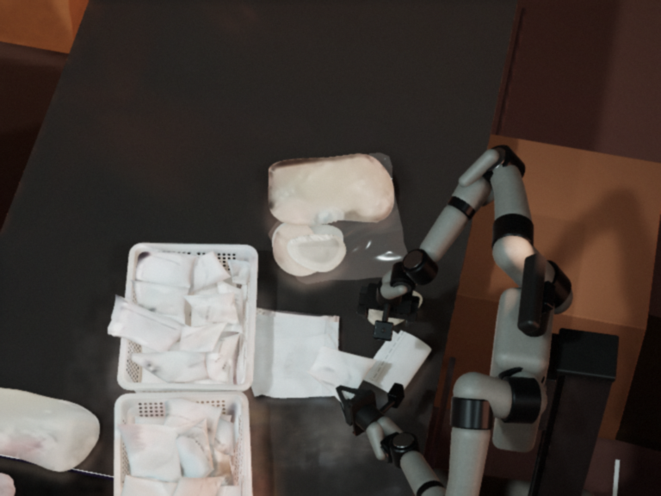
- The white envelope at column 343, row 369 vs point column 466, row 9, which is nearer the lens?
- The white envelope at column 343, row 369
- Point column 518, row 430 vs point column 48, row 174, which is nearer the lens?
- Point column 518, row 430
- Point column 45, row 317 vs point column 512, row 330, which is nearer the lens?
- Point column 512, row 330
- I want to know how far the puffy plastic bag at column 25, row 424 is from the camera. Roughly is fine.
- 4.5 m
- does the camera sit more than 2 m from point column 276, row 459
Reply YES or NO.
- YES
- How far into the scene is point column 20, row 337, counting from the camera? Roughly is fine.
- 4.7 m
